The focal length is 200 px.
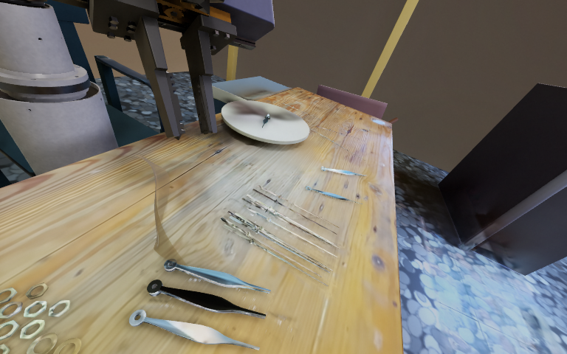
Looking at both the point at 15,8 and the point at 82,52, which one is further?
the point at 82,52

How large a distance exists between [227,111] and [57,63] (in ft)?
1.02

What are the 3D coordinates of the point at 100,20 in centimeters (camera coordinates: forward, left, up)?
(10.5, 9.7, 8.3)

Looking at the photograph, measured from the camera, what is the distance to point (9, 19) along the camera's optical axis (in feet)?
0.99

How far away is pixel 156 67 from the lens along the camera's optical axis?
0.363 feet

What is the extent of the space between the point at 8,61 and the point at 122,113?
83.0cm

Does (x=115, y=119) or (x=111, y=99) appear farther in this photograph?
(x=111, y=99)

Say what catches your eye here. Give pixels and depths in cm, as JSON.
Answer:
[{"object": "clear plastic sheet", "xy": [161, 182], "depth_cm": 25.1}]

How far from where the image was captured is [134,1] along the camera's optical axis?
0.318ft

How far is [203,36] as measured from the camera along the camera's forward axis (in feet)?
0.42

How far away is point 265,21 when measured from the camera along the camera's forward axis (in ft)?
0.49

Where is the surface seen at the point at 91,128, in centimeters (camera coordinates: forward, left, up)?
(43.1, 42.0, 10.6)

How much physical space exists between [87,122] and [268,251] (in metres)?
0.49

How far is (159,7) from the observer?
0.383ft

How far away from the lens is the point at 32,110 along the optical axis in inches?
14.00

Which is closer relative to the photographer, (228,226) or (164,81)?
(164,81)

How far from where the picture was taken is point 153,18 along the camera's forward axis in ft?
0.35

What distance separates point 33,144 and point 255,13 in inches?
21.27
